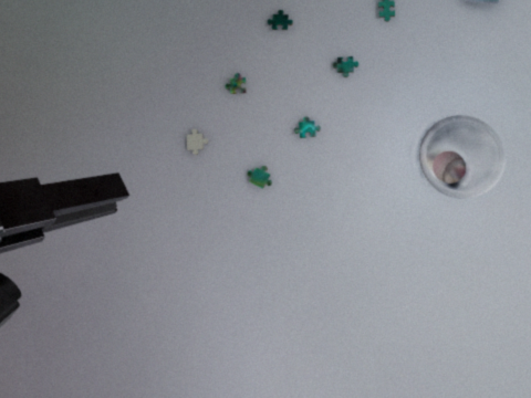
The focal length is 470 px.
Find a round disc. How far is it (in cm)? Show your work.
Position in the image: (458, 164)
Edge pixels: (419, 156), (505, 156)
Size in pixels = 505 - 419 = 86 px
True size ~ 6.7 cm
Distance from the camera = focal length * true size / size in pixels = 470 * 6.7 / 86 = 36.6 cm
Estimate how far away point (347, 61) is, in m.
0.390
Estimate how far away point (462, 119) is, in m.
0.378
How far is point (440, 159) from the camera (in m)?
0.385
